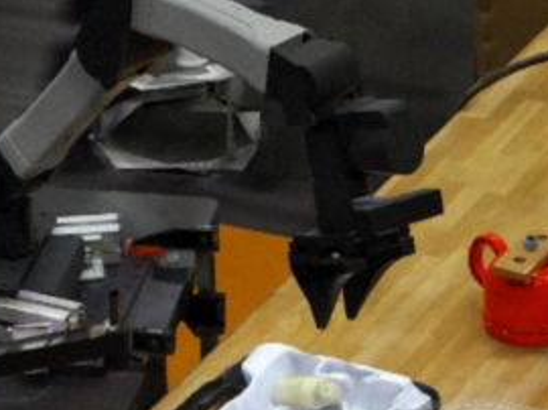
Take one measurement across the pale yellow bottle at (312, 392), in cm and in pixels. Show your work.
Actual size: about 7.7 cm
Opposite edges: (269, 392), (340, 392)
Size in the image = 340 - 269 = 71 px
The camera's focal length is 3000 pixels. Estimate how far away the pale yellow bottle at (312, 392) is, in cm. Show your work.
Distance from the camera = focal length * actual size / size in the image = 3000 * 7.7 / 71 = 325.4 cm
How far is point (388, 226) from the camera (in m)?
2.87
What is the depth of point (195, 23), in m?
2.98
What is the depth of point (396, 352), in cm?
326.5
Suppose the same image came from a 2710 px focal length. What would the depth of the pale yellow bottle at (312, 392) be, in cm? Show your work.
Distance from the camera = focal length * actual size / size in the image = 2710 * 7.7 / 71 = 293.9 cm
